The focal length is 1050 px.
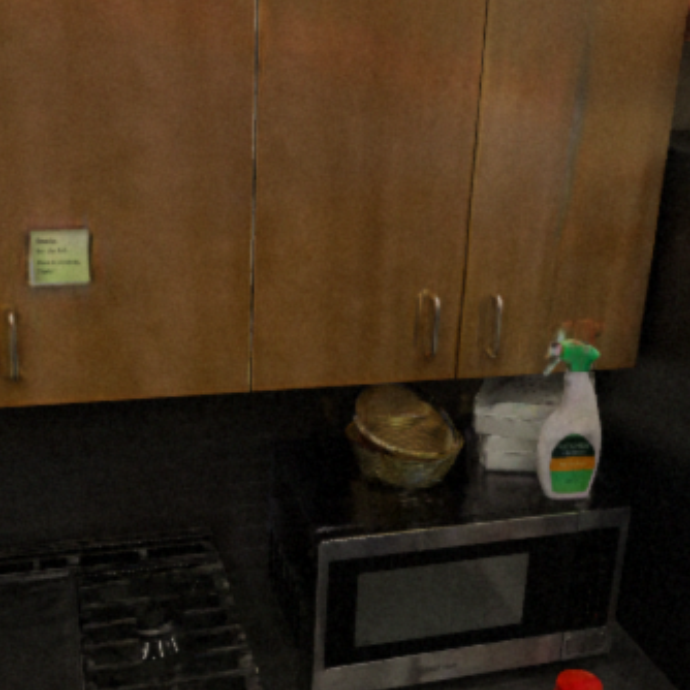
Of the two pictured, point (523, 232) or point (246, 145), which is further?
point (523, 232)

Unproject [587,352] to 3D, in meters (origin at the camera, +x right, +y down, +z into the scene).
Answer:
(0.392, 0.012, 1.678)

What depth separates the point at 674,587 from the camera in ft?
5.83

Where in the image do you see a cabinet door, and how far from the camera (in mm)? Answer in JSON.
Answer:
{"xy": [139, 7], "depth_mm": 1408}

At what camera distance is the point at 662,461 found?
1.80 m

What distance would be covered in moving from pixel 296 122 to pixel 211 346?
0.36 m

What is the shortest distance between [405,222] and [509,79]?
26.6 cm

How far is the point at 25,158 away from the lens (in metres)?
1.43

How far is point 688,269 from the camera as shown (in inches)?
66.49

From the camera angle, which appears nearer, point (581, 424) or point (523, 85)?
point (523, 85)

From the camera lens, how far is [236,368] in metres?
1.62

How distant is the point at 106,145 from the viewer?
4.778 ft

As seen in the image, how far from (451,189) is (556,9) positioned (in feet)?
1.02

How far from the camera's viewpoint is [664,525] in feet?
5.91

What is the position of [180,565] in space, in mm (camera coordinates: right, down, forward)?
(-296, 397, 1914)

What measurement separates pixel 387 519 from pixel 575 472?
328 millimetres

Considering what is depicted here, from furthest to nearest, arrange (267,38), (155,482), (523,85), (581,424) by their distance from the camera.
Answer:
(155,482), (581,424), (523,85), (267,38)

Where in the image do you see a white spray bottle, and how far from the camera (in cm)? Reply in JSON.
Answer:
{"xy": [579, 414], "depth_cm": 170.6}

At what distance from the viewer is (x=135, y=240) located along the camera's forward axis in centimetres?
151.1
